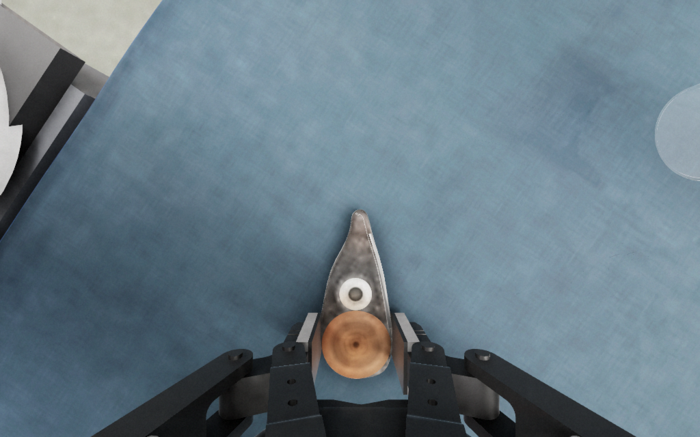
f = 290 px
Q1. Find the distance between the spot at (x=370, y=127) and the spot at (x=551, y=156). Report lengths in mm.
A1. Around 100 mm.

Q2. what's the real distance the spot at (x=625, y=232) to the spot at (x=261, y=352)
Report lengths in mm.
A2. Estimated: 210 mm.

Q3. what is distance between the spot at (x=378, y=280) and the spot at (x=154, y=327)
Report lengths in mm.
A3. 130 mm

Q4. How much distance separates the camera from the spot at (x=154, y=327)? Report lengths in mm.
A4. Roughly 163 mm.

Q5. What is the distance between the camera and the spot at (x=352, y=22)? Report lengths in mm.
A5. Approximately 157 mm.

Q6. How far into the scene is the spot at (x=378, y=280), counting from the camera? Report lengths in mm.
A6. Roughly 146 mm from the viewpoint.

